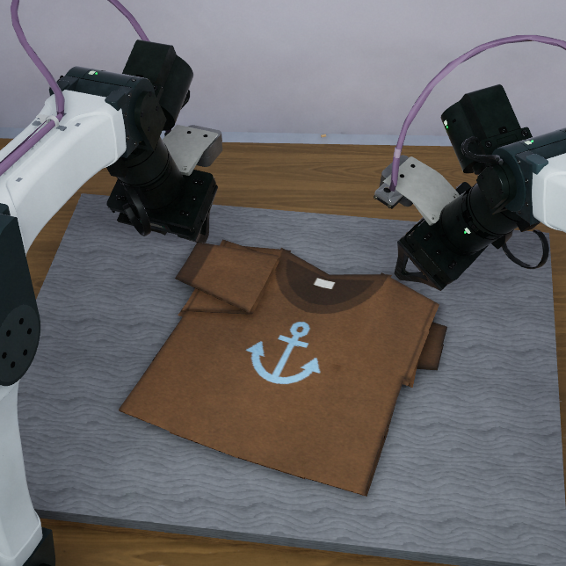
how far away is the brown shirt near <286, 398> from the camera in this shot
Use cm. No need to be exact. 93
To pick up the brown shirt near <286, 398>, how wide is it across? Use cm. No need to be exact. 26
